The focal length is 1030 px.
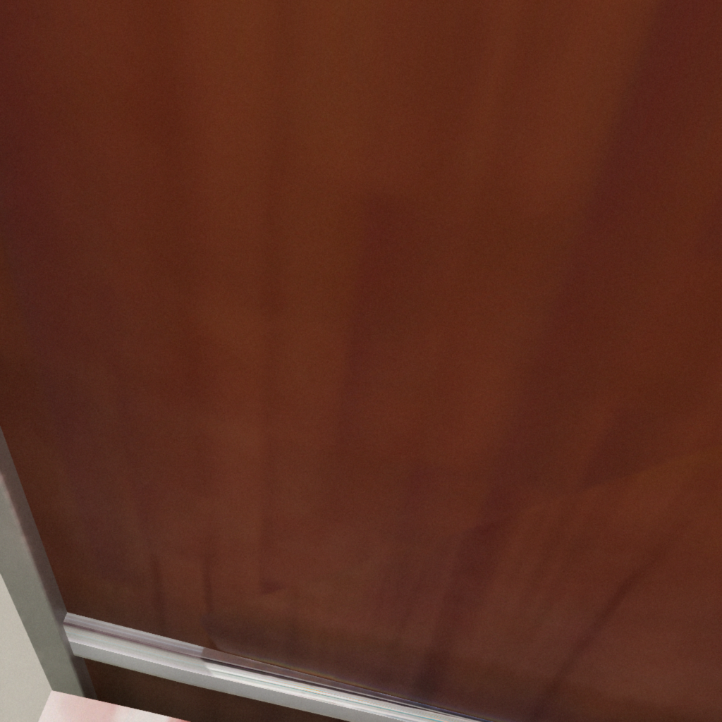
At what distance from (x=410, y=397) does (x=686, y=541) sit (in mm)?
183

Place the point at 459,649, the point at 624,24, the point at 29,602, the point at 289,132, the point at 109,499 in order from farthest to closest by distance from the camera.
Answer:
the point at 29,602 → the point at 459,649 → the point at 109,499 → the point at 289,132 → the point at 624,24

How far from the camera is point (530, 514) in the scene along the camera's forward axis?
59.0 centimetres

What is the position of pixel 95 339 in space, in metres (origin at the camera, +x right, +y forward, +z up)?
(-0.143, 0.553, 0.012)

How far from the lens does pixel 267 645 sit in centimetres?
83.5

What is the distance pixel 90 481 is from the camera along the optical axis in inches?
26.81

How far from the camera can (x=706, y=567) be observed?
592 mm

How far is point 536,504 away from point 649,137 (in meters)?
0.261

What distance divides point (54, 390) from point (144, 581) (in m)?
0.242

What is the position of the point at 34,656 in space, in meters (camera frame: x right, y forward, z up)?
(-0.495, 1.560, -0.448)

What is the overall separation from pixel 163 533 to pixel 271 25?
1.420 feet

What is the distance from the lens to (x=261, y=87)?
1.302 ft

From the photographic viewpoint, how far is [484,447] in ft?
1.802

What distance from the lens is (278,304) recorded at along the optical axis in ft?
1.625

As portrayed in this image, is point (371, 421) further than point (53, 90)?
Yes

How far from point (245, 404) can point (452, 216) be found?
0.194 m

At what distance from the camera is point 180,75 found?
0.401m

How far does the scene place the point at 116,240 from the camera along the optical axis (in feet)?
1.592

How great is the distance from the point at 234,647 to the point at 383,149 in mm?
562

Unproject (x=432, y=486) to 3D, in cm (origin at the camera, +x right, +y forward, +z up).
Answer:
(4.1, 59.0, -7.2)

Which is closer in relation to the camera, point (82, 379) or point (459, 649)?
point (82, 379)

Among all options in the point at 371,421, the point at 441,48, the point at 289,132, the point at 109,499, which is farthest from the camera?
the point at 109,499
